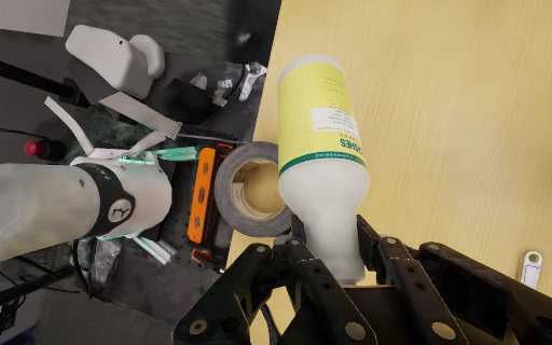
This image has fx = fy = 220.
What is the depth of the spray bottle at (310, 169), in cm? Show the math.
Real size ≈ 6.1 cm
Endpoints: (279, 170), (366, 169)
Apparent size = √((366 - 279)² + (170 - 169)²) = 87 px
Distance = focal length · real size / apparent size = 220 · 6.1 / 87 = 15.4 cm
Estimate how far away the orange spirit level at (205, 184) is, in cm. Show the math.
Real size ≈ 19.3 cm
Endpoints: (196, 242), (212, 148)
Apparent size = √((212 - 196)² + (242 - 148)²) = 95 px
Distance = focal length · real size / apparent size = 220 · 19.3 / 95 = 44.7 cm
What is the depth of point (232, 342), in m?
0.07
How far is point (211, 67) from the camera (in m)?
0.49
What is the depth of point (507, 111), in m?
0.28
